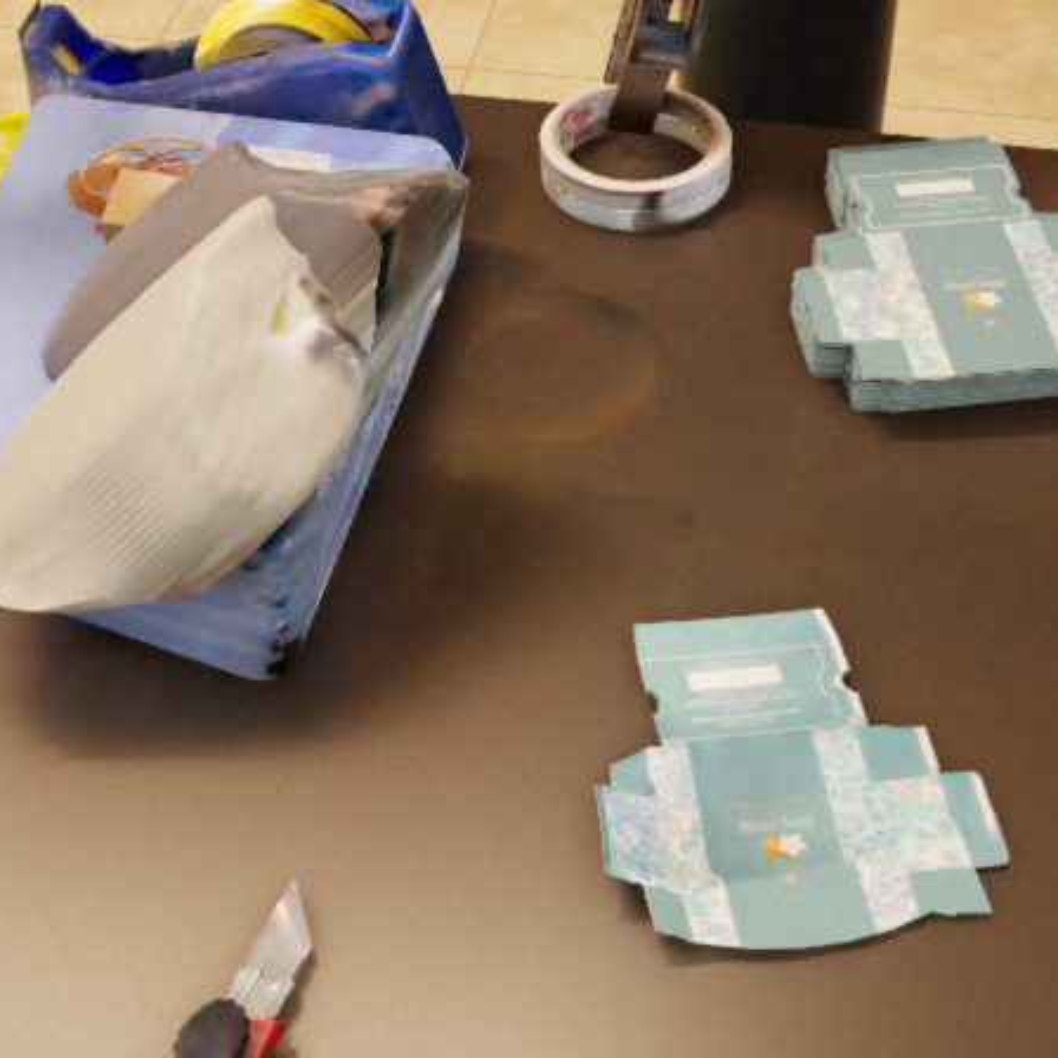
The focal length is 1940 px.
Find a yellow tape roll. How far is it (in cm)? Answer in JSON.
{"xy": [298, 12], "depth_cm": 92.4}
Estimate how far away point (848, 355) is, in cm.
85.7
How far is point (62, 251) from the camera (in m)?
0.861
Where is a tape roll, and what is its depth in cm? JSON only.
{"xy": [634, 223], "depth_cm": 95.3}
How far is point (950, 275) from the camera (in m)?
0.877
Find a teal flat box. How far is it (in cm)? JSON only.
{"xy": [950, 225], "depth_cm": 90.3}
